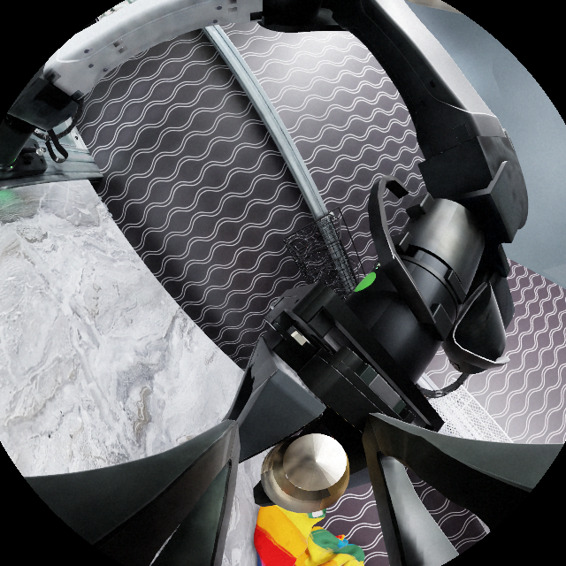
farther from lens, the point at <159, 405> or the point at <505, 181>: The point at <159, 405>.
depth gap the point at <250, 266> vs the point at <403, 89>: 429 mm.
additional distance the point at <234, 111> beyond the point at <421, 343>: 291 mm.
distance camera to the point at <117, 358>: 214 mm.
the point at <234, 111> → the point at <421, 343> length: 511 mm.
